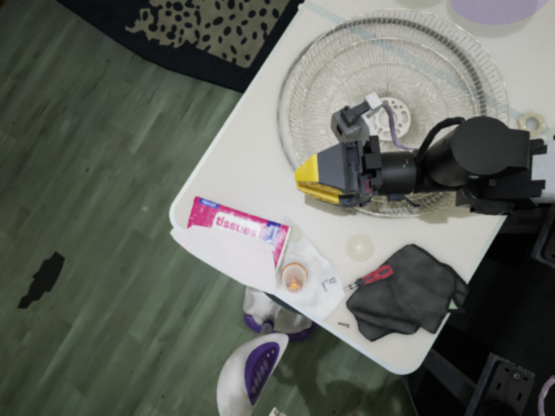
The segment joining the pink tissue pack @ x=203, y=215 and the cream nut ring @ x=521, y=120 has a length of 69.0 centimetres.
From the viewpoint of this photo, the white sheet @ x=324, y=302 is 57.5 centimetres away.
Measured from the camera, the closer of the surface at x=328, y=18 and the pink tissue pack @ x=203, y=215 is the pink tissue pack @ x=203, y=215.
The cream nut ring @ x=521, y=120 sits 58.1 centimetres from the camera.
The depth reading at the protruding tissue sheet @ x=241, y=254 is 49.5 centimetres.
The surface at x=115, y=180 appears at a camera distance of 119.4 centimetres.
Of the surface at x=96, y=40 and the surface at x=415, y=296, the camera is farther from the surface at x=96, y=40.
